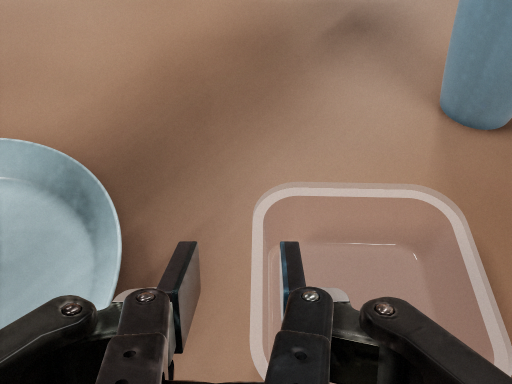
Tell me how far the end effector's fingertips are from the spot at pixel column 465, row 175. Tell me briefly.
18.9 centimetres, roughly.
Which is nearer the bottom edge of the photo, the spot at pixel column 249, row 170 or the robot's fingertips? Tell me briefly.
The robot's fingertips are nearer the bottom of the photo than the spot at pixel column 249, row 170.
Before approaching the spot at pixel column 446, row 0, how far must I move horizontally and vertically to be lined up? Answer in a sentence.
18.1 centimetres right and 12.0 centimetres up should do it.
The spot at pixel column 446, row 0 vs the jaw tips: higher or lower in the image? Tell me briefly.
The spot at pixel column 446, row 0 is higher in the image.
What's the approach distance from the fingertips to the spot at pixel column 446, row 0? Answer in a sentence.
That'd be 33.2 centimetres.
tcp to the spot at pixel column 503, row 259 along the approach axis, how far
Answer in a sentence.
The spot at pixel column 503, row 259 is 7.9 centimetres ahead.
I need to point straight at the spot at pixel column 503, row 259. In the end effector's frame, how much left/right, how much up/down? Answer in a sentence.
The alignment correction needed for the spot at pixel column 503, row 259 in the gripper's own frame is 13.9 centimetres right and 3.4 centimetres down.
